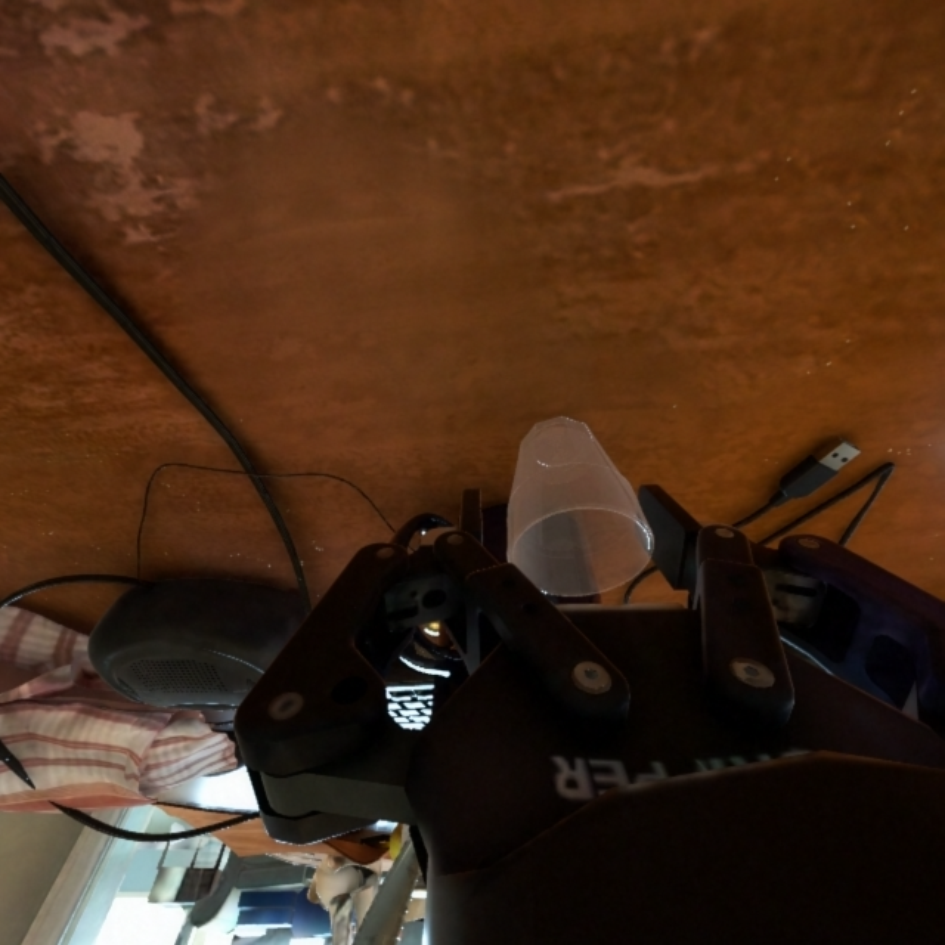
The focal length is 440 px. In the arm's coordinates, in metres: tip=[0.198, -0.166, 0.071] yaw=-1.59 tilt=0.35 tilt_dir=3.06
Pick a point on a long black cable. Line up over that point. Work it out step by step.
Long black cable: pixel (78, 272)
Spot straight below the gripper: (546, 453)
Gap right in the image: about -0.165 m
Gap up in the image: about 0.079 m
Image right, in the arm's axes = (cos(yaw), sin(yaw)) = (cos(-1.59), sin(-1.59)) = (-0.019, -1.000)
Image up, in the arm's axes = (-sin(yaw), cos(yaw)) = (1.000, -0.019)
Move = gap right * image right + gap up * image up = -0.165 * (-0.019, -1.000) + 0.079 * (1.000, -0.019) = (0.082, 0.163) m
New position = tip + move = (0.198, -0.166) + (0.082, 0.163) = (0.280, -0.003) m
Distance to move = sqrt(0.082^2 + 0.163^2) = 0.182 m
Lined up before the move (within 0.02 m)? 0.182 >= 0.02, so no
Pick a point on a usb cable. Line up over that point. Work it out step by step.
Usb cable: pixel (790, 485)
Spot straight below the gripper: (546, 453)
Gap right in the image: about 0.117 m
Gap up in the image: about -0.022 m
Image right, in the arm's axes = (cos(yaw), sin(yaw)) = (cos(-1.59), sin(-1.59)) = (-0.019, -1.000)
Image up, in the arm's axes = (-sin(yaw), cos(yaw)) = (1.000, -0.019)
Move = gap right * image right + gap up * image up = 0.117 * (-0.019, -1.000) + (-0.022) * (1.000, -0.019) = (-0.024, -0.117) m
New position = tip + move = (0.198, -0.166) + (-0.024, -0.117) = (0.174, -0.283) m
Distance to move = sqrt((-0.024)^2 + (-0.117)^2) = 0.119 m
Lined up before the move (within 0.02 m)? 0.119 >= 0.02, so no
